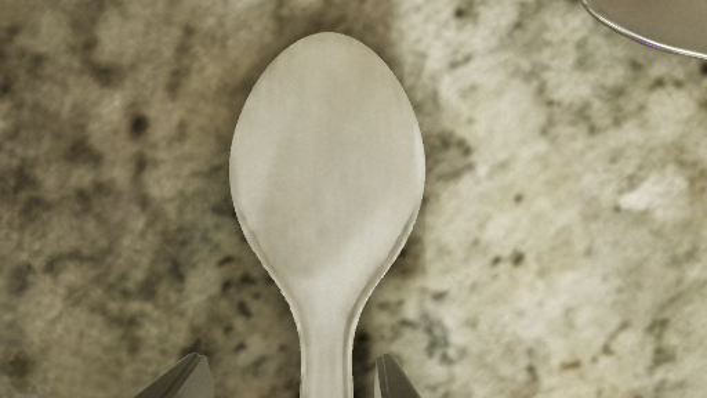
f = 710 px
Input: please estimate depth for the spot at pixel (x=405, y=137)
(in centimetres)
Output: Maybe 13.2 cm.
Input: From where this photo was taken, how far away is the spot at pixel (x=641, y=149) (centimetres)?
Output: About 14.0 cm from the camera.
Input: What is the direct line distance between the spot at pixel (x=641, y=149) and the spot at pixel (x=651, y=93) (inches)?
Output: Just about 0.4 in.
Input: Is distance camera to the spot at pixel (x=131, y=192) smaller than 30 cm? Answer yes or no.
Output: Yes.
